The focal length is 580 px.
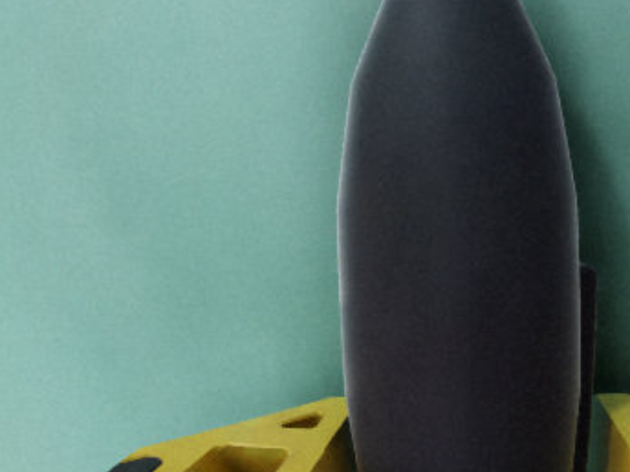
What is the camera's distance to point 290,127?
0.320 ft

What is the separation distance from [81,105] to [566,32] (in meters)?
0.098

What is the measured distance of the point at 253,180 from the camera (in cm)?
10.3

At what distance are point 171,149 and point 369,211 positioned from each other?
0.199 feet

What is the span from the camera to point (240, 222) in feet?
0.350

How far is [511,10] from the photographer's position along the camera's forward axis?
0.059 meters

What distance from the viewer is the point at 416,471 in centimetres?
6.4

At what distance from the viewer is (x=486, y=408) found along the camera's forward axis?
0.059 metres

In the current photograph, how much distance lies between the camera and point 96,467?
154 millimetres

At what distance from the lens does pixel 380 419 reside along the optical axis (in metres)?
0.066

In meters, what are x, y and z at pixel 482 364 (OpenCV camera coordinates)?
(0.017, 0.014, 0.059)

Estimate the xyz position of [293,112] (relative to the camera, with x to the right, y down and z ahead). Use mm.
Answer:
(-4, -21, 97)

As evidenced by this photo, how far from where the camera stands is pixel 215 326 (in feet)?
0.381

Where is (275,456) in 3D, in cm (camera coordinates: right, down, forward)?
(-0.6, 2.9, 7.3)

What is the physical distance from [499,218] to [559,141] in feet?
0.042
